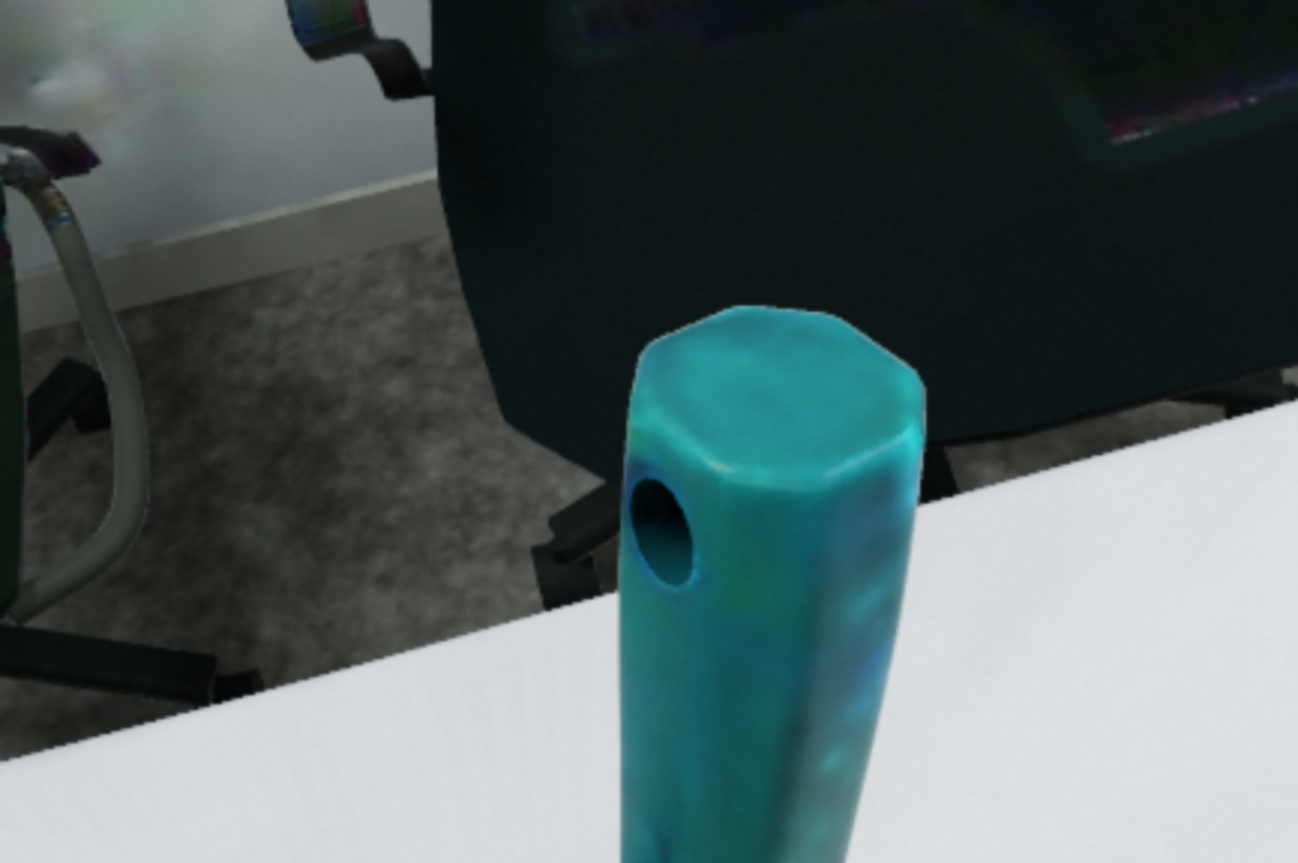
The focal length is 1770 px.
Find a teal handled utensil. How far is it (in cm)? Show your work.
Pixel: (753, 753)
Opposite edges: (618, 604), (899, 624)
Span in the image = √((899 - 618)² + (624 - 604)²) = 282 px
True span ≈ 2.3 cm
Distance from the camera = focal length × true span / span in the image = 1770 × 2.3 / 282 = 14.4 cm
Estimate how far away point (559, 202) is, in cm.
99.8
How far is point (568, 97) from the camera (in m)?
1.049
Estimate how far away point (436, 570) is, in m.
1.384
